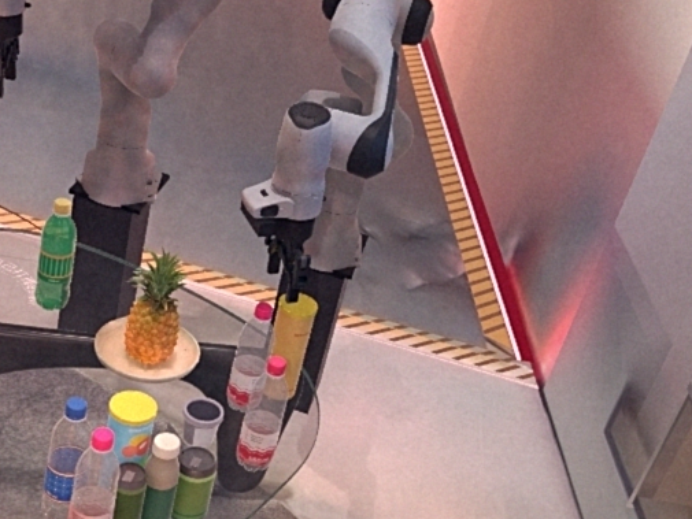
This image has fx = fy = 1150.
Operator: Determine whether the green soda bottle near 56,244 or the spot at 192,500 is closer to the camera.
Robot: The spot at 192,500
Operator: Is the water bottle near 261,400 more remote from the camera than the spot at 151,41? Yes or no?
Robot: No
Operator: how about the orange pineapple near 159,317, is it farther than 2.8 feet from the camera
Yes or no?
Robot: Yes
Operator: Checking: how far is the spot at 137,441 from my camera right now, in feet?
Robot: 5.7 feet
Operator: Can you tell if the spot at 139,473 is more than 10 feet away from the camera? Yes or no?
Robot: No
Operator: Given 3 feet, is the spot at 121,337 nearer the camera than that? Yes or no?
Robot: No
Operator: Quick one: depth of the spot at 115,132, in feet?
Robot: 8.3 feet
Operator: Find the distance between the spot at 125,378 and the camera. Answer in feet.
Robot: 6.9 feet
